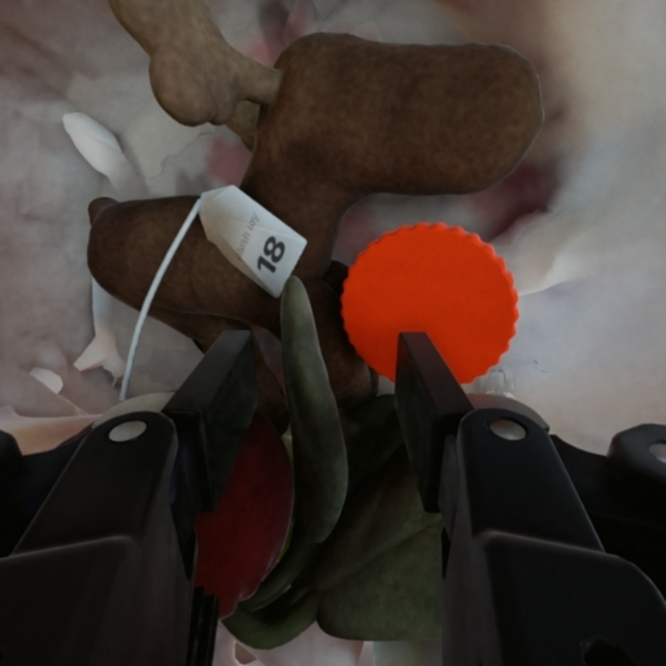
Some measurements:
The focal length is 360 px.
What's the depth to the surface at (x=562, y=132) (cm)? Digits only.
11
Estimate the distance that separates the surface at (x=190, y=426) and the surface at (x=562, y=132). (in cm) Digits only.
13
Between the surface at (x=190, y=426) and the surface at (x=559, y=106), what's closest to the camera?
surface at (x=190, y=426)
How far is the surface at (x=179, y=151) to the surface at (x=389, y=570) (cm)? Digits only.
20
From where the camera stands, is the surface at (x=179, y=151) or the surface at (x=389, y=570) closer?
surface at (x=389, y=570)
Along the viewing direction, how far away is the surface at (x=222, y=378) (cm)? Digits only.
7
